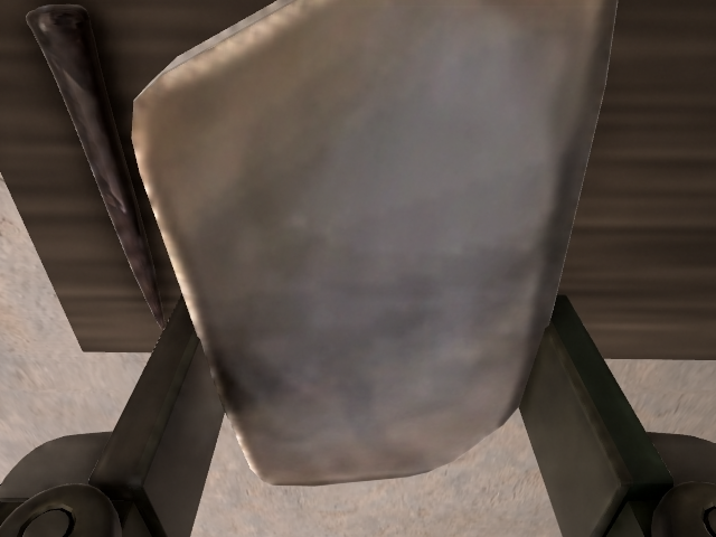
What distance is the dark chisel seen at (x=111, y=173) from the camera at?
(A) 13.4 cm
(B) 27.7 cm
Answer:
(A)
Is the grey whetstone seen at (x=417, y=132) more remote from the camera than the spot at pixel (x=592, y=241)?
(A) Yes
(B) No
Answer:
(B)
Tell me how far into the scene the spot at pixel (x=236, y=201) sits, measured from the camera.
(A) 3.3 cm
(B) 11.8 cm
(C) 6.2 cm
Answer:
(C)
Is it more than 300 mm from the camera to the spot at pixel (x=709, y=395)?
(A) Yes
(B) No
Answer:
(A)
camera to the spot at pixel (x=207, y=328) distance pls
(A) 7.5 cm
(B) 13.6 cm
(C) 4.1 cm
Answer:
(A)
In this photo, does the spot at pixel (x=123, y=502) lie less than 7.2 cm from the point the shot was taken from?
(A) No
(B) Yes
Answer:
(B)
